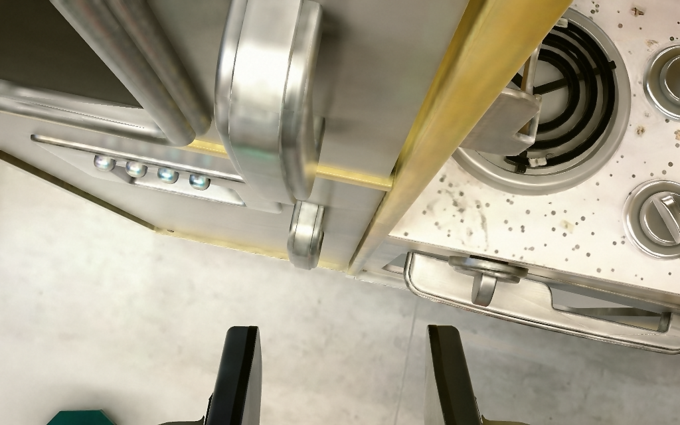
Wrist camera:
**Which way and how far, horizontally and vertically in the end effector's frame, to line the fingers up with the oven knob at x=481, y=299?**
right 10.0 centimetres, down 19.5 centimetres

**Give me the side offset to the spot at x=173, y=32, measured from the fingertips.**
left 4.2 centimetres

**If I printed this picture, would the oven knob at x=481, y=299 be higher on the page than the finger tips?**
yes

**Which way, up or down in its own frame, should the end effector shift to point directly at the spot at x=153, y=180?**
down

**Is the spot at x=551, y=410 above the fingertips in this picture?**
no

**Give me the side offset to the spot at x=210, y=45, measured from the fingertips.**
left 3.3 centimetres

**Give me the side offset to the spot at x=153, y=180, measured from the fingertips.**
left 13.0 centimetres

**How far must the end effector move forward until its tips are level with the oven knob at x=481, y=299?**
32.1 centimetres

